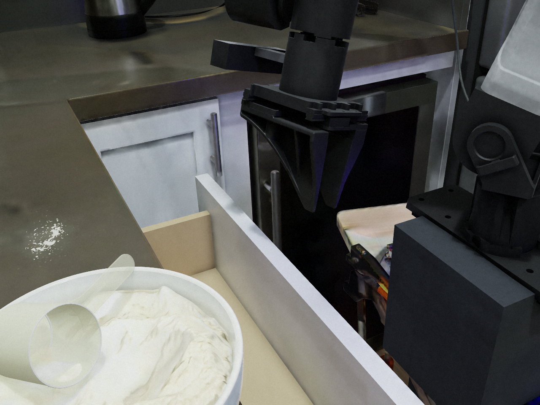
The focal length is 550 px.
From the viewpoint of this shot, is the scoop located at <48, 322> under 30 centimeters away?
No

Is the spot at pixel <103, 241> nearer the camera than the white bowl located at <154, 276>, or is it the reverse? Answer in a sentence.
Between the spot at pixel <103, 241> and the white bowl located at <154, 276>, the lens is nearest to the white bowl located at <154, 276>.

please estimate depth for the spot at pixel <487, 26>
I need it in centimeters. A rough figure will do. Answer in a sentence.
In camera coordinates, the spot at pixel <487, 26> has a depth of 125 centimeters.

Estimate how far from the lens the electric kettle located at <100, 27> is. I need it in centimeters. A rough figure will do. Answer in a sentence.
The z-distance from the camera to the electric kettle located at <100, 27> is 125 centimeters.

Pick the farther one: the spot at pixel <260, 188> or the spot at pixel <102, 95>. Answer in a sentence.
Seen from the camera, of the spot at pixel <260, 188> and the spot at pixel <102, 95> the further one is the spot at pixel <260, 188>.

The spot at pixel <308, 222> is how far from the camera (centimeters)? A rough figure will do. Answer in a sentence.
Seen from the camera, the spot at pixel <308, 222> lies at a depth of 129 centimeters.

Which object has the greater depth, the spot at pixel <353, 100> or the spot at pixel <146, 287>? Answer in a sentence.
For the spot at pixel <353, 100> versus the spot at pixel <146, 287>, the deeper object is the spot at pixel <353, 100>.

